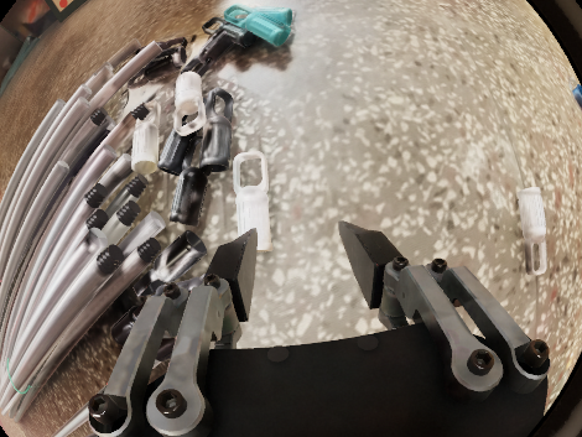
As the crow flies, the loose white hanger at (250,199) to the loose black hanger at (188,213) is 2.2 inches.
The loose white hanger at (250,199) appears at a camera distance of 7.4 inches.
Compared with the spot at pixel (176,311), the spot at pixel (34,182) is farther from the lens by 5.4 inches.
